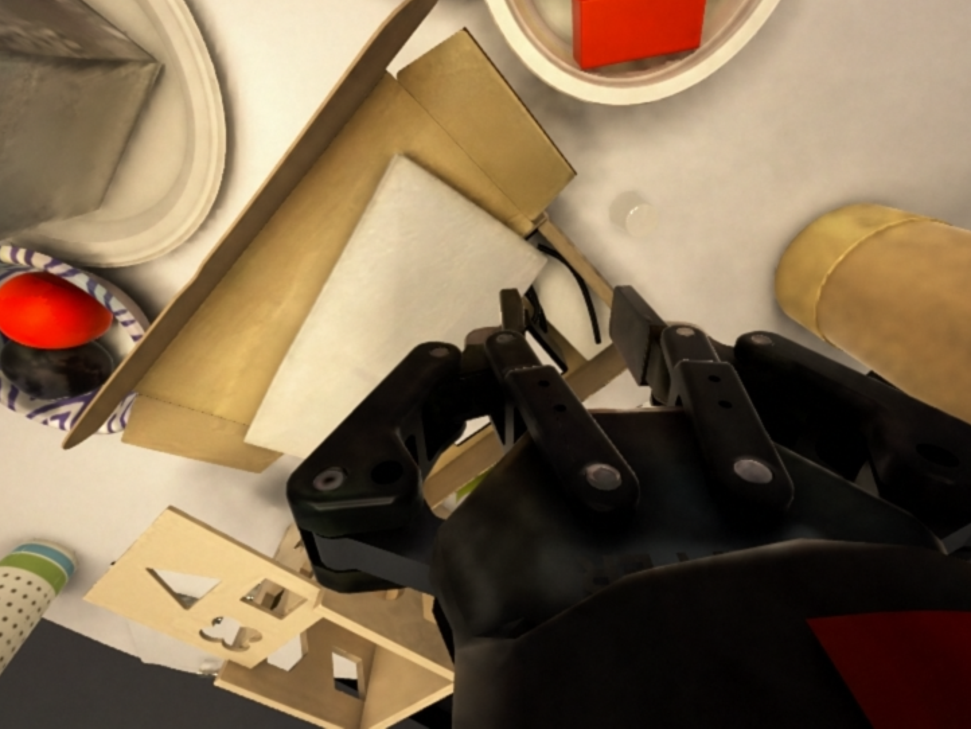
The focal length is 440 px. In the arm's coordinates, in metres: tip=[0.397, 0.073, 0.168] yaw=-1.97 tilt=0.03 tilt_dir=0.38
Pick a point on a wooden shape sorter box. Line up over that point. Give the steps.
Wooden shape sorter box: at (353, 623)
Going straight down, the gripper lands at: (527, 216)
Offset right in the picture ≈ -0.126 m
Offset up in the picture ≈ -0.240 m
Picture right, in the arm's axes = (cos(yaw), sin(yaw)) = (cos(-1.97), sin(-1.97)) = (-0.389, -0.921)
Picture up, in the arm's axes = (-sin(yaw), cos(yaw)) = (0.921, -0.389)
Move = offset right × picture right + offset up × picture up = -0.126 × (-0.389, -0.921) + (-0.240) × (0.921, -0.389) = (-0.172, 0.209) m
New position = tip + move = (0.397, 0.073) + (-0.172, 0.209) = (0.225, 0.282) m
Length of the move = √((-0.172)² + 0.209²) = 0.271 m
Lined up already (within 0.02 m)? 0.271 ≥ 0.02, so no
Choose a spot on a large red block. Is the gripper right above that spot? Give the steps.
Large red block: at (615, 32)
Going straight down, the gripper lands at: (527, 216)
Offset right in the picture ≈ 0.036 m
Offset up in the picture ≈ 0.099 m
Picture right, in the arm's axes = (cos(yaw), sin(yaw)) = (cos(-1.97), sin(-1.97)) = (-0.389, -0.921)
Picture up, in the arm's axes = (-sin(yaw), cos(yaw)) = (0.921, -0.389)
Move = offset right × picture right + offset up × picture up = 0.036 × (-0.389, -0.921) + 0.099 × (0.921, -0.389) = (0.077, -0.072) m
New position = tip + move = (0.397, 0.073) + (0.077, -0.072) = (0.474, 0.001) m
Length of the move = √(0.077² + (-0.072)²) = 0.105 m
Lined up (within 0.02 m)? 0.105 ≥ 0.02, so no
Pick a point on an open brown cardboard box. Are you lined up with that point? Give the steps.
Open brown cardboard box: at (495, 163)
Going straight down, the gripper lands at: (527, 216)
Offset right in the picture ≈ -0.023 m
Offset up in the picture ≈ 0.042 m
Picture right, in the arm's axes = (cos(yaw), sin(yaw)) = (cos(-1.97), sin(-1.97)) = (-0.389, -0.921)
Picture up, in the arm's axes = (-sin(yaw), cos(yaw)) = (0.921, -0.389)
Move = offset right × picture right + offset up × picture up = -0.023 × (-0.389, -0.921) + 0.042 × (0.921, -0.389) = (0.048, 0.005) m
New position = tip + move = (0.397, 0.073) + (0.048, 0.005) = (0.445, 0.078) m
Length of the move = √(0.048² + 0.005²) = 0.048 m
Lined up (within 0.02 m)? 0.048 ≥ 0.02, so no
